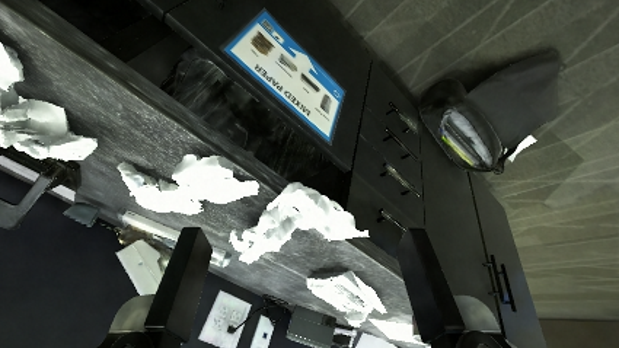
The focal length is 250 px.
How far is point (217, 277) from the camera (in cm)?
89.0
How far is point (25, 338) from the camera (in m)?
0.578
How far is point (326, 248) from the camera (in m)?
0.500
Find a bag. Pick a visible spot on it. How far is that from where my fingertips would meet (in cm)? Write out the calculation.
Where the fingertips would meet: at (304, 213), depth ~ 12.0 cm
Bag: at (487, 111), depth ~ 92.6 cm
Ahead = object depth - fingertip depth = 92.6 - 12.0 = 80.6 cm
Right of the fingertips ~ 68.2 cm
Down from the fingertips ~ -24.4 cm
Total distance = sqrt(ahead**2 + right**2 + down**2) = sqrt(80.6**2 + 68.2**2 + (-24.4)**2) = 108.4 cm
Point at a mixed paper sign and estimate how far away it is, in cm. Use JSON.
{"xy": [315, 76], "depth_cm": 62.9}
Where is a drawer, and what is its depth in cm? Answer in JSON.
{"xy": [372, 168], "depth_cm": 64.5}
